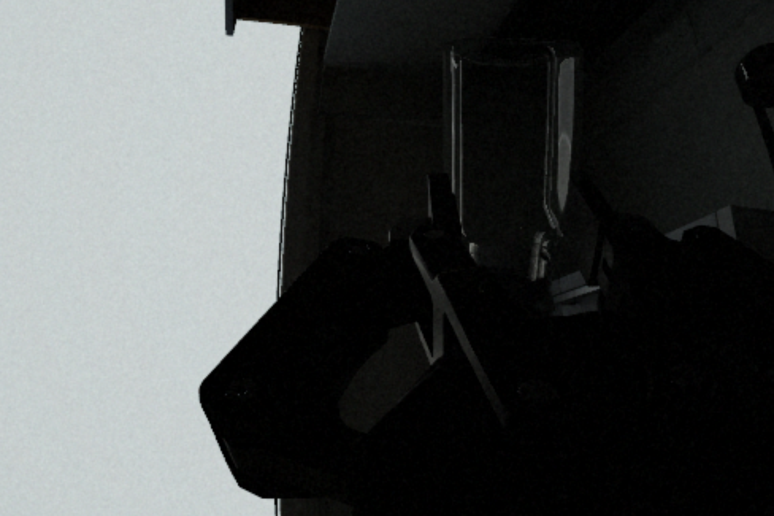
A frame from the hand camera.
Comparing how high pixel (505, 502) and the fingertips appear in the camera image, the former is lower.
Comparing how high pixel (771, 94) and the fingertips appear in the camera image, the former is higher.
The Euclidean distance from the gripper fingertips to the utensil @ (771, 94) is 392 mm.
